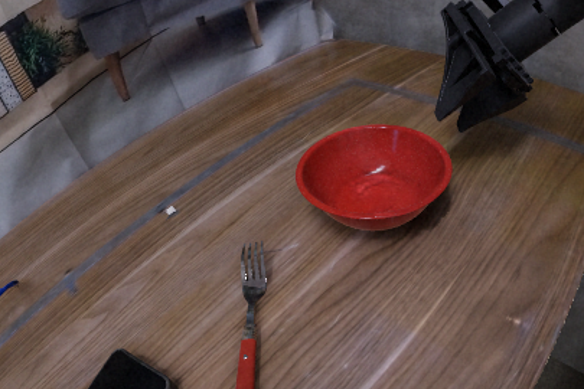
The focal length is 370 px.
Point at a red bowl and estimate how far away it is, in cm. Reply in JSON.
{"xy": [391, 189], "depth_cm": 41.9}
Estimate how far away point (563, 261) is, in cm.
31.4
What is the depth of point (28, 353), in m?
0.30
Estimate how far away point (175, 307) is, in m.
0.34
